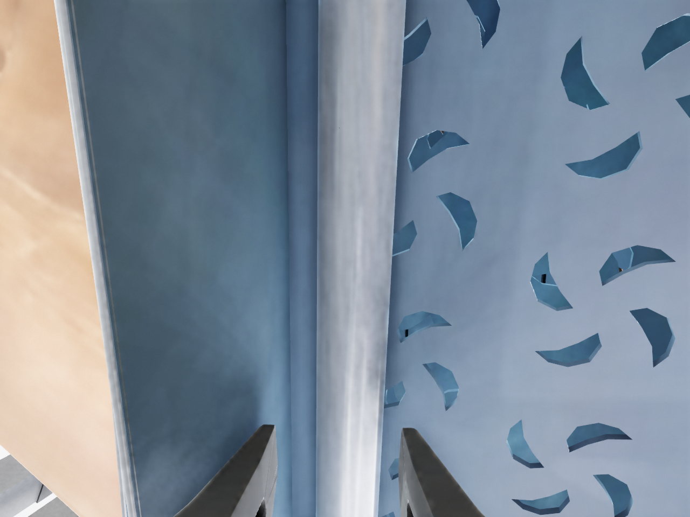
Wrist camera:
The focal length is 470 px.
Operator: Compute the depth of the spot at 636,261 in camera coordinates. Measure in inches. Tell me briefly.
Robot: The spot at 636,261 sits about 4.9 in away.
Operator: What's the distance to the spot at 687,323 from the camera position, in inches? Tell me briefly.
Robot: I'd say 3.6 in.
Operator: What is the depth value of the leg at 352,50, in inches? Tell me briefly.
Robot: Roughly 3.2 in.
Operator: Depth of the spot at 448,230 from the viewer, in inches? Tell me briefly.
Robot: Around 3.9 in.
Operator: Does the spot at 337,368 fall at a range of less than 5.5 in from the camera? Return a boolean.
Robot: True
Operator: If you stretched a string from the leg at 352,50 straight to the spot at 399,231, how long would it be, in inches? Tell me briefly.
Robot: It comes to 2.8 in.
